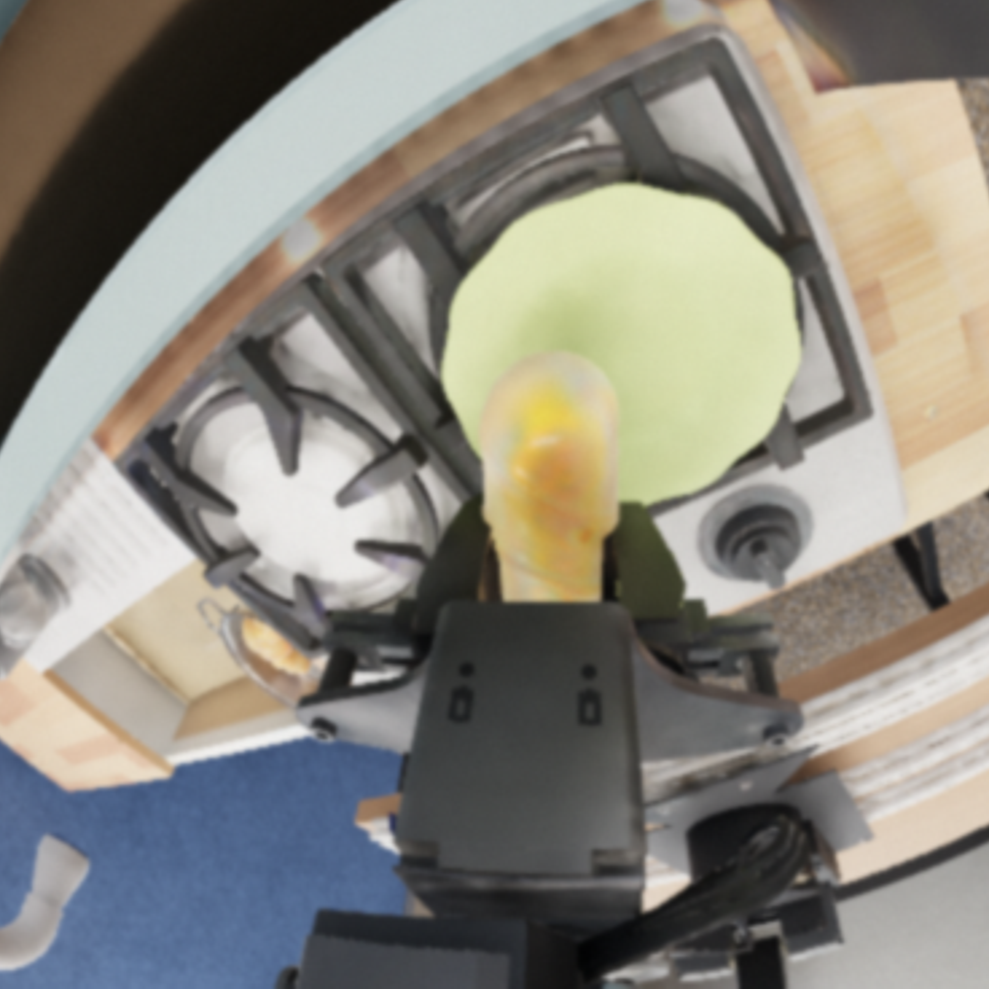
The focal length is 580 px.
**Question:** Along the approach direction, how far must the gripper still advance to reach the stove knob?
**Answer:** Estimated 4.3 centimetres.

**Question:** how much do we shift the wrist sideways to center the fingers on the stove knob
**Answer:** Close to 8.1 centimetres right.

